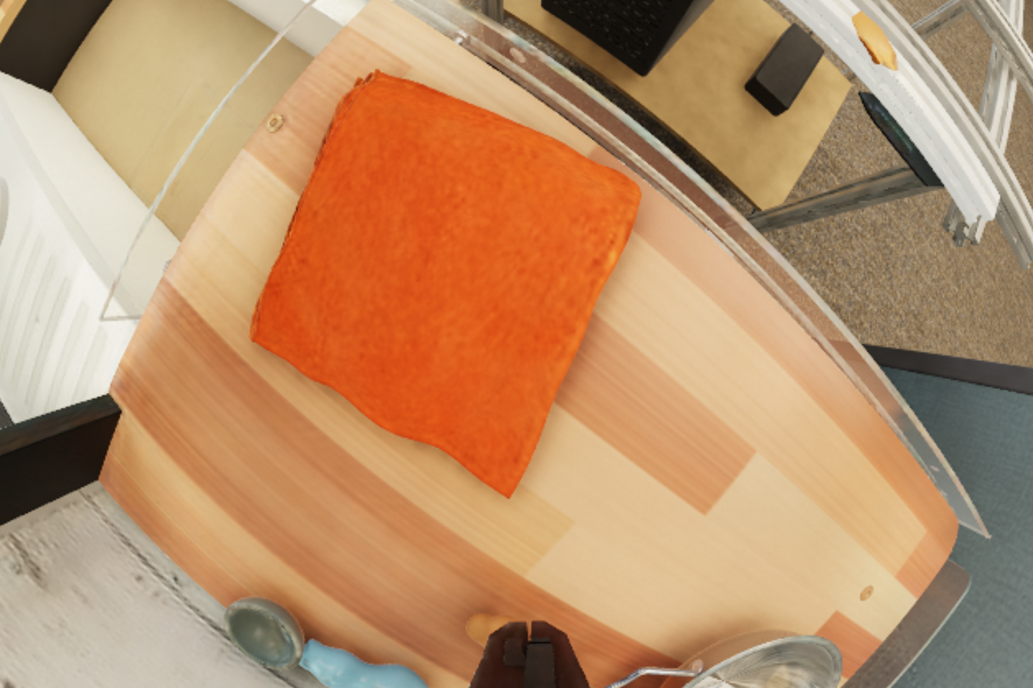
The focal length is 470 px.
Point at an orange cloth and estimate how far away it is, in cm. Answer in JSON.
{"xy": [438, 255], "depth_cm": 14.1}
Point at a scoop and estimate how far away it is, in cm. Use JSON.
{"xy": [278, 637], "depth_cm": 14.8}
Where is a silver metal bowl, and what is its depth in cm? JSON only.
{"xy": [764, 667], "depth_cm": 16.0}
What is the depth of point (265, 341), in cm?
14.4
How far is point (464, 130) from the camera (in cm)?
14.0
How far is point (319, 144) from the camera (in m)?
0.15
